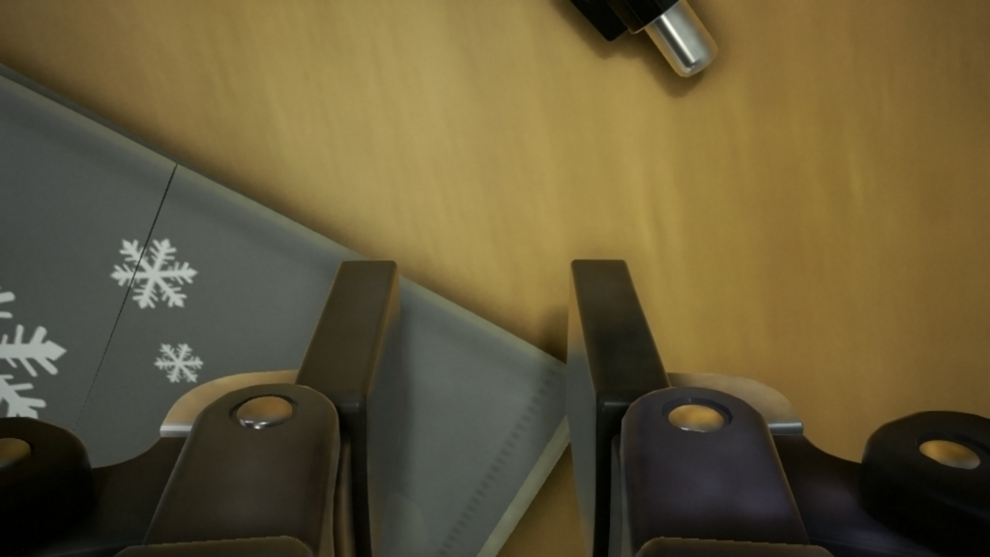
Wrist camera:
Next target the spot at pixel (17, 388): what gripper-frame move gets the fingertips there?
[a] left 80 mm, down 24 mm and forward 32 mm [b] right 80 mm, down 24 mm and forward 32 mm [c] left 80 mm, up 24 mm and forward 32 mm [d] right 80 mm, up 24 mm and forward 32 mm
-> [a] left 80 mm, down 24 mm and forward 32 mm
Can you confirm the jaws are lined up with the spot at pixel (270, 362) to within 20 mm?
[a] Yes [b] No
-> [b] No
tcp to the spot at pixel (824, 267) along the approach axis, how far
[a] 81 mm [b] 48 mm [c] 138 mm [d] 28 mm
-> [d] 28 mm
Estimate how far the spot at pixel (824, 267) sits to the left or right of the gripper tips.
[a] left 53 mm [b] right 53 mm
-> [b] right 53 mm
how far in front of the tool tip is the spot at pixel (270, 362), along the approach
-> 29 mm
